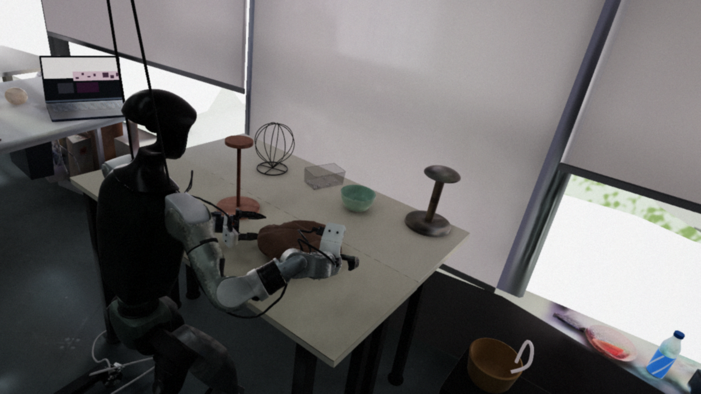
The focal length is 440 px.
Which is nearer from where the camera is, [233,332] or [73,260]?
[233,332]

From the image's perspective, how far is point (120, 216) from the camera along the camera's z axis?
3.098 feet

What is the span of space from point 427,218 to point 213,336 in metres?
1.147

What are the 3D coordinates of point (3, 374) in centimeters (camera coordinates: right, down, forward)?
(-134.4, 68.9, 169.7)

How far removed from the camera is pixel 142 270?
3.152ft

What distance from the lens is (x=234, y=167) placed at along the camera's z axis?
1.803m

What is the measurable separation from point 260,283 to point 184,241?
0.179 meters

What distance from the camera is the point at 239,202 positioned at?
1.496 meters

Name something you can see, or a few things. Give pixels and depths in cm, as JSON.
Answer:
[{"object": "dark hat stand", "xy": [435, 222], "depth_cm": 158.2}, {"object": "clear plastic box", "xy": [319, 181], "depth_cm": 170.5}, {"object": "brown wooden hat stand", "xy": [233, 142], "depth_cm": 137.4}, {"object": "black wire hat stand", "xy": [275, 164], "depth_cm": 180.4}, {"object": "green bowl", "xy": [358, 196], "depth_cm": 167.1}]

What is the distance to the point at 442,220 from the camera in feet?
5.264

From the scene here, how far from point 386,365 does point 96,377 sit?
1166mm

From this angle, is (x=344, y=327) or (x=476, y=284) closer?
(x=344, y=327)

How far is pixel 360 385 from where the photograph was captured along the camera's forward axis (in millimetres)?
1470

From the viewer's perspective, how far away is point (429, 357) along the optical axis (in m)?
2.062

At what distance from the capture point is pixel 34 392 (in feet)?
5.409

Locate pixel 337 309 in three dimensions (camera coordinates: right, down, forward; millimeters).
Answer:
(-33, 292, 1137)

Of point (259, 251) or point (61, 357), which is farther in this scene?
point (61, 357)

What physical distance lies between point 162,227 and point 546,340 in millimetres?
1541
